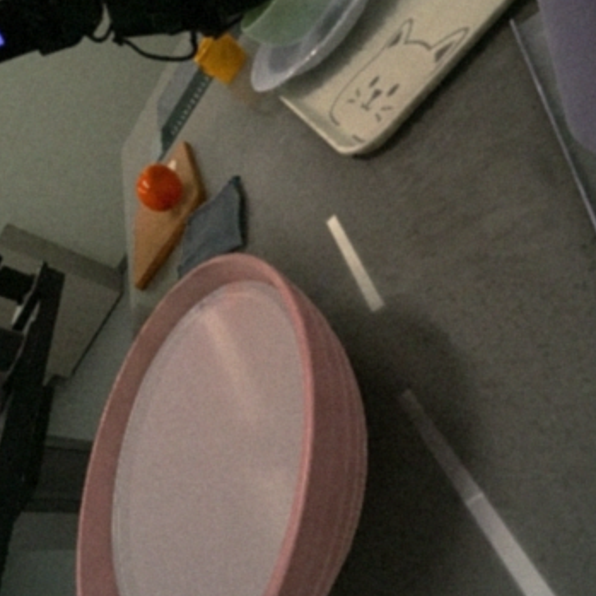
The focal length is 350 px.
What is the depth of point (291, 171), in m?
0.39
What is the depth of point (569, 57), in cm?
11.7
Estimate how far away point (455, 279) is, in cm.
20.6
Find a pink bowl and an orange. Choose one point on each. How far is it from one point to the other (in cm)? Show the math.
Pink bowl: at (327, 376), depth ≈ 14.5 cm
Orange: at (168, 192), depth ≈ 56.9 cm
Offset in the image plane ≈ 28.3 cm
Depth offset = 56.9 - 14.5 = 42.4 cm
Total distance = √(offset in the image plane² + depth offset²) = √(28.3² + 42.4²) = 51.0 cm
